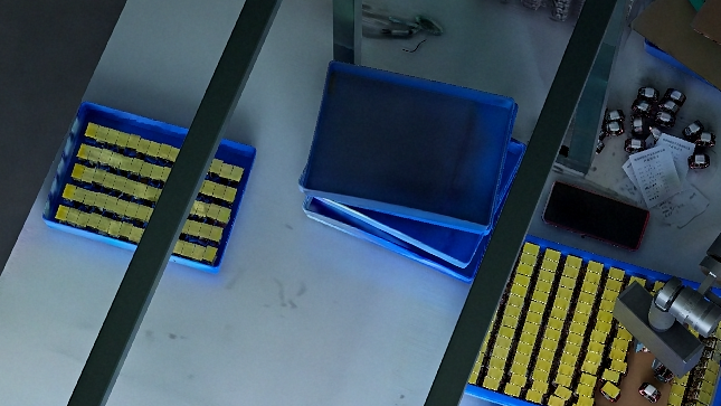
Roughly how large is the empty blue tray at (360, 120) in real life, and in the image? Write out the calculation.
Physical size ≈ 31.3 cm
Opposite edges: (315, 126), (501, 165)
Apparent size = sqrt((501 - 315)^2 + (165 - 126)^2) = 190 px
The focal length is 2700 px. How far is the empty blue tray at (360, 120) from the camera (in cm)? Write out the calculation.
Distance = focal length * physical size / apparent size = 2700 * 31.3 / 190 = 444.8 cm
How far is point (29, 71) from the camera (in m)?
5.47
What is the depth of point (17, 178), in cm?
539.8
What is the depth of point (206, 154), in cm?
351.3
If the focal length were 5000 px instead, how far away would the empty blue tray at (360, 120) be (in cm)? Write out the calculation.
Distance = focal length * physical size / apparent size = 5000 * 31.3 / 190 = 823.7 cm
